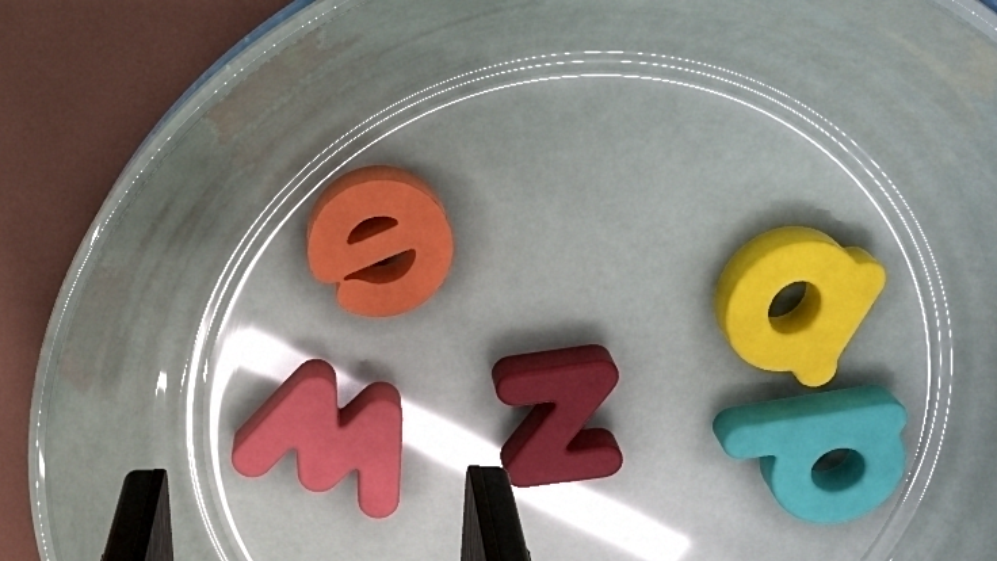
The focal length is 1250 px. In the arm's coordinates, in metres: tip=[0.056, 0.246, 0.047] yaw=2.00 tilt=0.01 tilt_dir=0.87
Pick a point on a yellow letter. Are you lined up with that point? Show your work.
Yellow letter: pixel (798, 342)
Spot straight below the gripper: (318, 411)
Offset right in the picture ≈ 0.088 m
Offset up in the picture ≈ 0.014 m
Picture right, in the arm's axes = (cos(yaw), sin(yaw)) = (cos(2.00), sin(2.00)) = (-0.416, 0.909)
Picture up, in the arm's axes = (-sin(yaw), cos(yaw)) = (-0.909, -0.416)
Move = offset right · picture right + offset up · picture up = 0.088 · (-0.416, 0.909) + 0.014 · (-0.909, -0.416) = (-0.049, 0.074) m
New position = tip + move = (0.056, 0.246) + (-0.049, 0.074) = (0.007, 0.320) m
Length of the move = √((-0.049)² + 0.074²) = 0.089 m
Lined up (within 0.02 m)? 0.089 ≥ 0.02, so no
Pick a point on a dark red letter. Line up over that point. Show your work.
Dark red letter: pixel (577, 454)
Spot straight below the gripper: (318, 411)
Offset right in the picture ≈ 0.050 m
Offset up in the picture ≈ -0.009 m
Picture right, in the arm's axes = (cos(yaw), sin(yaw)) = (cos(2.00), sin(2.00)) = (-0.416, 0.909)
Picture up, in the arm's axes = (-sin(yaw), cos(yaw)) = (-0.909, -0.416)
Move = offset right · picture right + offset up · picture up = 0.050 · (-0.416, 0.909) + (-0.009) · (-0.909, -0.416) = (-0.013, 0.049) m
New position = tip + move = (0.056, 0.246) + (-0.013, 0.049) = (0.043, 0.295) m
Length of the move = √((-0.013)² + 0.049²) = 0.051 m
Lined up before the move (within 0.02 m)? 0.051 ≥ 0.02, so no
